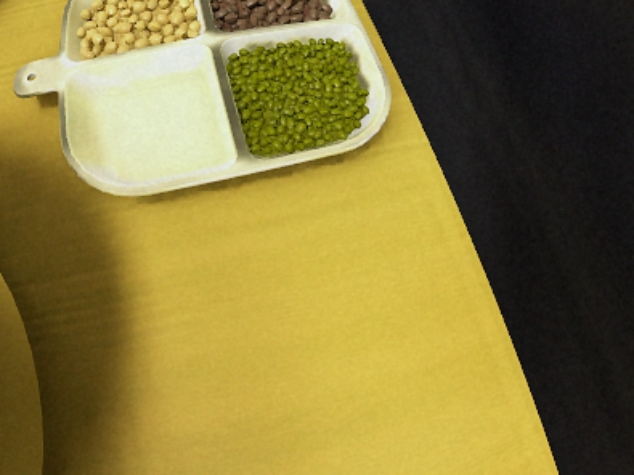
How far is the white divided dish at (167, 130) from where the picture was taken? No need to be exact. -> 22 cm
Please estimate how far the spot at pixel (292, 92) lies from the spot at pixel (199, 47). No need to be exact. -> 5 cm
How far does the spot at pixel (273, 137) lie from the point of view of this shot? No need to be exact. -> 22 cm
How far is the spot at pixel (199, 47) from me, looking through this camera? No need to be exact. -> 22 cm
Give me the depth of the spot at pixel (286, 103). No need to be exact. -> 23 cm
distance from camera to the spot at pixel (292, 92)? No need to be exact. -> 23 cm
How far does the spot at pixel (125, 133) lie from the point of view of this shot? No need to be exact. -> 22 cm
